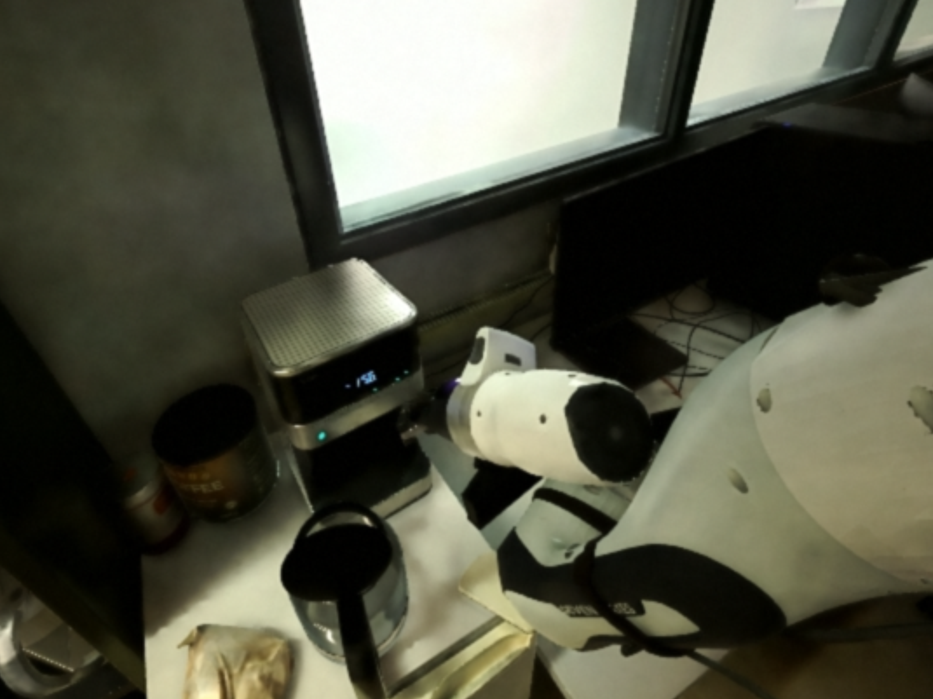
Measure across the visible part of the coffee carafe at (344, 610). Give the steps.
Real size ~ 13.4 cm
Edge pixels: (305, 630), (408, 579)
Apparent size = sqrt((408 - 305)**2 + (630 - 579)**2) = 115 px
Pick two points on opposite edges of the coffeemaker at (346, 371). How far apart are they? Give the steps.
Real size ~ 40.2 cm
Edge pixels: (312, 270), (395, 512)
Apparent size = sqrt((395 - 312)**2 + (512 - 270)**2) = 256 px
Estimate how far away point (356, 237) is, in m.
0.999
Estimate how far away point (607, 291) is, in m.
0.965
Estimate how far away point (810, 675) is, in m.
1.193
